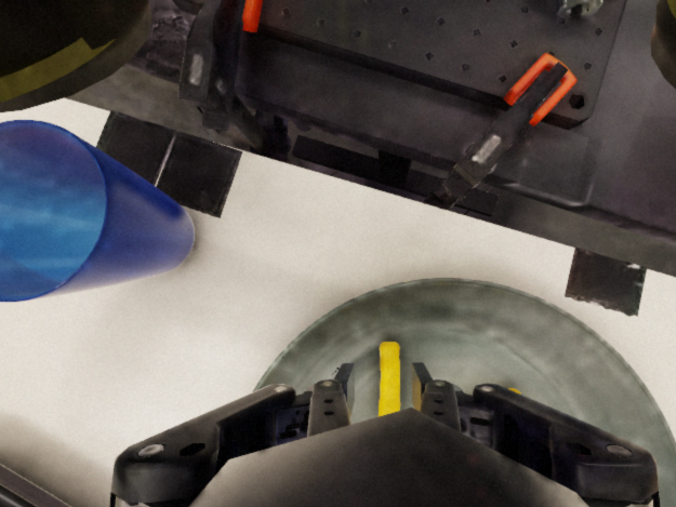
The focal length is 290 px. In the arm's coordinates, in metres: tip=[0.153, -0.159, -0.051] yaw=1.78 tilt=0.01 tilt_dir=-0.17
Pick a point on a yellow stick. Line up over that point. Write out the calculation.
Yellow stick: at (389, 371)
Spot straight below the gripper: (383, 376)
Offset right in the picture ≈ 0.004 m
Offset up in the picture ≈ 0.003 m
Picture right, in the arm's axes = (cos(yaw), sin(yaw)) = (cos(1.78), sin(1.78)) = (-0.208, 0.978)
Picture up, in the arm's axes = (-sin(yaw), cos(yaw)) = (-0.978, -0.208)
Move = offset right × picture right + offset up × picture up = 0.004 × (-0.208, 0.978) + 0.003 × (-0.978, -0.208) = (-0.004, 0.003) m
Goal = tip + move = (0.153, -0.159) + (-0.004, 0.003) = (0.149, -0.156) m
Distance to move = √((-0.004)² + 0.003²) = 0.005 m
Lined up before moving (within 0.02 m)? 0.005 < 0.02, so yes
